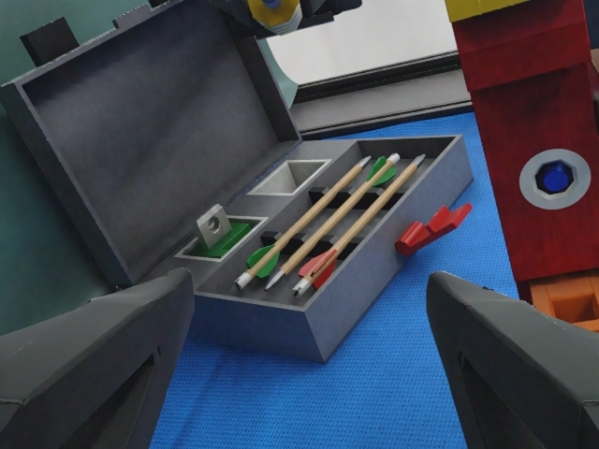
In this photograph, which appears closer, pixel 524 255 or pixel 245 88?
pixel 524 255

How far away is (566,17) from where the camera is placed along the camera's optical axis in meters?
0.169

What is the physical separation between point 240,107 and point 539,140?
50.2 cm

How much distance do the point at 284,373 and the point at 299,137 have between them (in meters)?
0.292

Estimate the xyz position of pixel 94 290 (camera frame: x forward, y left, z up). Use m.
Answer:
(0.584, 0.167, -0.054)

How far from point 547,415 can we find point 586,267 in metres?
0.129

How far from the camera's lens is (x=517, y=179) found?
0.665ft

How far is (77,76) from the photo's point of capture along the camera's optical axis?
0.551m

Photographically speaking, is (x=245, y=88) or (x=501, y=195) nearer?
(x=501, y=195)

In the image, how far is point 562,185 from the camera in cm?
20.1

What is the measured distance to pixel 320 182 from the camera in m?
0.615

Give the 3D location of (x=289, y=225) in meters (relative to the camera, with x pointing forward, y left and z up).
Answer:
(0.586, 0.008, -0.001)

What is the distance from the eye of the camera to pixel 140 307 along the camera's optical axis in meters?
0.130

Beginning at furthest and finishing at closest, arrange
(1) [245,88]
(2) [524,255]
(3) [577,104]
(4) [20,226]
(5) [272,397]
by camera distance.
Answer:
1. (1) [245,88]
2. (4) [20,226]
3. (5) [272,397]
4. (2) [524,255]
5. (3) [577,104]

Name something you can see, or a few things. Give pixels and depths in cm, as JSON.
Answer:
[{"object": "green arrow", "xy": [260, 269], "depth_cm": 52.2}, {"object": "red arrow", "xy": [314, 275], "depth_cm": 48.2}]

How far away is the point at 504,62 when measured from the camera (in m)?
0.177

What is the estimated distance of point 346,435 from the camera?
401mm

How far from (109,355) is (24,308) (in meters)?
0.454
